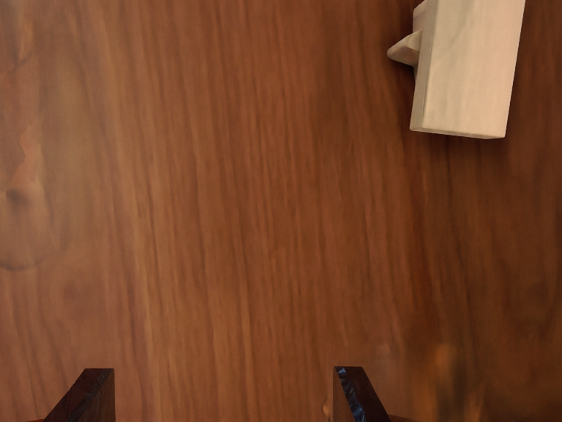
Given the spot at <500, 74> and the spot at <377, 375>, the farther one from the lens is the spot at <377, 375>.
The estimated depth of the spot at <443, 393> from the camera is 25.2 cm.
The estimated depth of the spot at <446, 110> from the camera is 20.1 cm.
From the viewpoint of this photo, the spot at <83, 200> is 23.3 cm away.
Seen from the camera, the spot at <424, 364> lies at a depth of 25.1 cm.
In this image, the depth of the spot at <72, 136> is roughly 23.0 cm.
